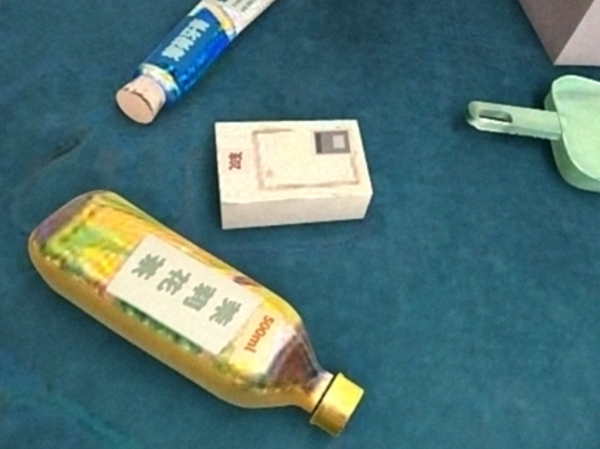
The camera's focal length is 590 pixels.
Input: I want to know how far the yellow tea bottle located at (216, 314) is from the camera. (Unit: cm) Roughly is fine. Digits only.
Output: 33
Input: Point (232, 365) or point (557, 17), which one's closer?
Output: point (232, 365)
Input: Does the camera see point (142, 109) from a shorter distance than point (164, 267)? (yes/no)
Output: no
Input: Tell me the distance between the camera and point (93, 201). (Unit: cm) Roughly is fine. Digits only.
Output: 37
